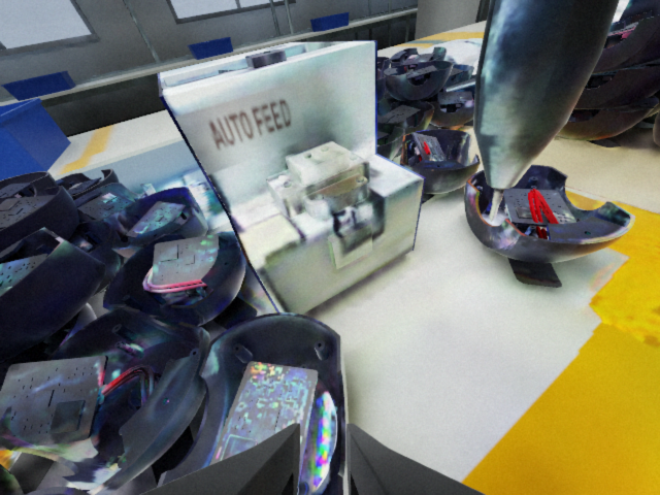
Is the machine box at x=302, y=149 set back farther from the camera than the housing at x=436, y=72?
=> No
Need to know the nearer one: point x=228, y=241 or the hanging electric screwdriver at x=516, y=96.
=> The hanging electric screwdriver at x=516, y=96
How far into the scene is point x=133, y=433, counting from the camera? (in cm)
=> Approximately 10.8 cm
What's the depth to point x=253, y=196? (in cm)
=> Approximately 15.6 cm
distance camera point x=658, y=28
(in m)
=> Approximately 0.212 m
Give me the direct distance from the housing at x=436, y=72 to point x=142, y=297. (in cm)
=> Approximately 46.1 cm
